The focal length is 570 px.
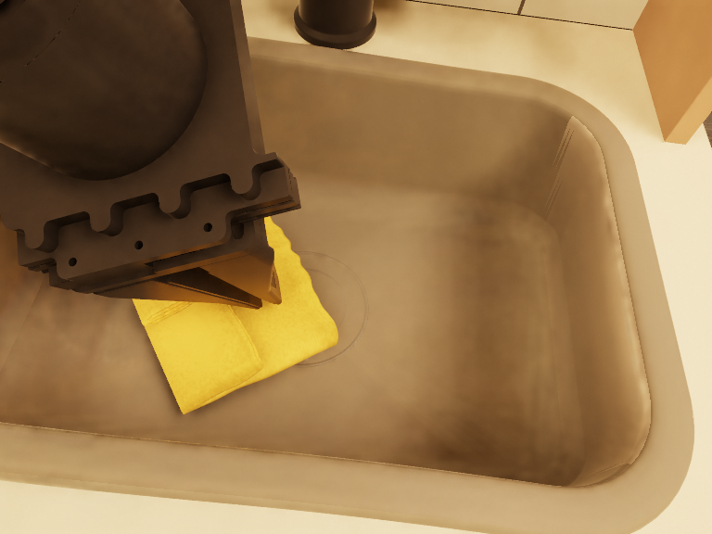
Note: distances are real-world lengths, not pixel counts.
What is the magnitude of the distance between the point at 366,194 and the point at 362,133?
35 millimetres

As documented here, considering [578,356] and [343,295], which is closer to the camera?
[578,356]

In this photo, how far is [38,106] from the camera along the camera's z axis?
0.375 feet

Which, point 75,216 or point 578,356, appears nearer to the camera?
point 75,216

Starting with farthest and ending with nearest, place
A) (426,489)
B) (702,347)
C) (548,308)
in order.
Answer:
(548,308) > (702,347) > (426,489)

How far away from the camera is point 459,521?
14.1 centimetres

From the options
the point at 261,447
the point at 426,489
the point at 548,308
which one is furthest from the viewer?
the point at 548,308

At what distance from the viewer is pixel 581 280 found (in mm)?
229

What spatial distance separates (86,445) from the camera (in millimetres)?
143

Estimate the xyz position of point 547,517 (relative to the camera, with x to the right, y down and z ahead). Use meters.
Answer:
(0.048, 0.063, 0.142)

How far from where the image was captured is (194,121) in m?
0.148

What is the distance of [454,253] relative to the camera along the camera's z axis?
27.3cm

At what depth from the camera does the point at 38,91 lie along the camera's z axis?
11.1 centimetres

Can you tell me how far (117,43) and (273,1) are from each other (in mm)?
163

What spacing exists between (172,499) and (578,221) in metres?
0.187

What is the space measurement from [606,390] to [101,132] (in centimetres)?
17.5

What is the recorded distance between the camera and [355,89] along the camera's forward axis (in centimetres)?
24.0

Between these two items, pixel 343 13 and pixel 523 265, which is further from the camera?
pixel 523 265

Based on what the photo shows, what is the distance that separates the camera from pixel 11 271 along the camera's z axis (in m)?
0.225

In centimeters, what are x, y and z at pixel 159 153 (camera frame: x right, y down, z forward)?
(-5.1, -2.9, 14.7)

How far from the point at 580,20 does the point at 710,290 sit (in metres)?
0.148

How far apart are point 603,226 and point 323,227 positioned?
4.98 inches

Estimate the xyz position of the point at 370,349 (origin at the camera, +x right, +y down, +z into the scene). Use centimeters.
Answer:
(0.6, 3.5, 24.2)
